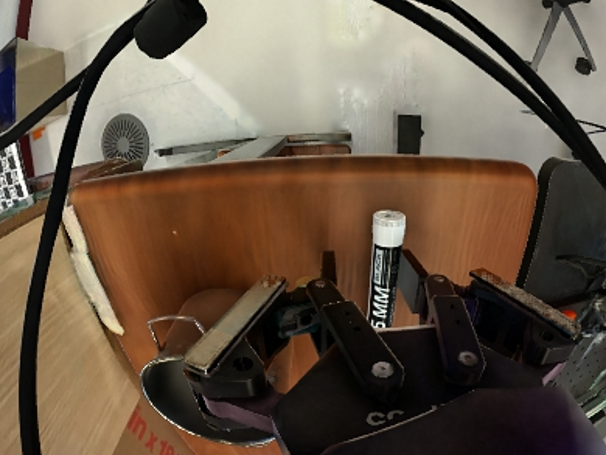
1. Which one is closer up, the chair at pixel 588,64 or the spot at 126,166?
The spot at 126,166.
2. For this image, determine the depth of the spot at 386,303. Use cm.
17.0 cm.
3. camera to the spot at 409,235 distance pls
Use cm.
17.0 cm.
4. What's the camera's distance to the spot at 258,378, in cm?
7.4 cm.
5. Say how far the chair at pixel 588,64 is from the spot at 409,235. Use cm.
131.8 cm.
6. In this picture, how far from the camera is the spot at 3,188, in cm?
25.8 cm.
